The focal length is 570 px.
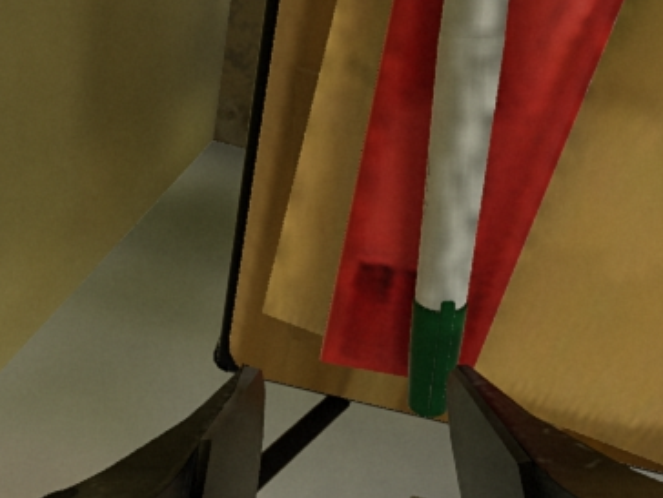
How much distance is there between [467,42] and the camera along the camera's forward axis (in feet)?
0.48

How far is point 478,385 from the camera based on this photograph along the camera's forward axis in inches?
4.86

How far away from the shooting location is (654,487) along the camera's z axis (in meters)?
0.07

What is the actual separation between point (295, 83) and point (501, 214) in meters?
0.12

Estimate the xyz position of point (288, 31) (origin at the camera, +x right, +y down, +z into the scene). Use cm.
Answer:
(-1.9, -8.7, 25.3)

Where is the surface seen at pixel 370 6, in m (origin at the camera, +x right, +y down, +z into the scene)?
(0.010, -0.068, 0.180)

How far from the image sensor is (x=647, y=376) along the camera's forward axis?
0.740 feet

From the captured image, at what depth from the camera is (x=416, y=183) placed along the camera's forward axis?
17.6cm

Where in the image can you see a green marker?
[478,46]

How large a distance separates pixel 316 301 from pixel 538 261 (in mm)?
83

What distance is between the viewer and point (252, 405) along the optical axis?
0.13m

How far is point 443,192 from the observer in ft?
0.53

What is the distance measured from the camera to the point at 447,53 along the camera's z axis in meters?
0.15

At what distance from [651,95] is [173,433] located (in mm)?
169
